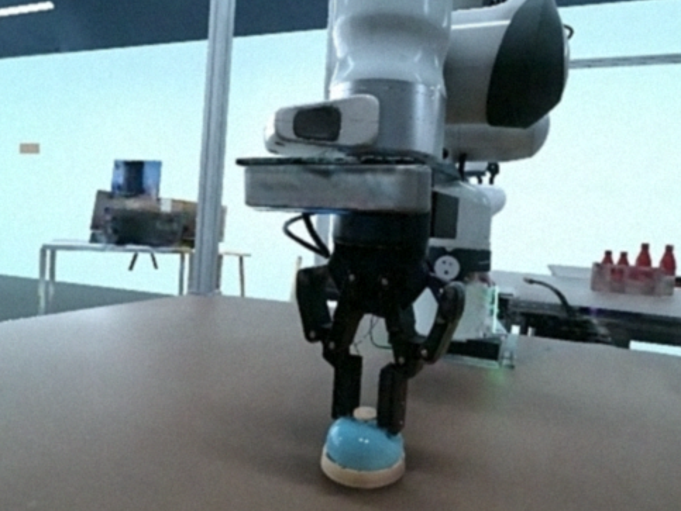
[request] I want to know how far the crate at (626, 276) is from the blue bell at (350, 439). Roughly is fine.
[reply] ~69 in
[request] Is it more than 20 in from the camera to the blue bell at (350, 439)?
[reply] no
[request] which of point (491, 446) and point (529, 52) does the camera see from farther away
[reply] point (491, 446)
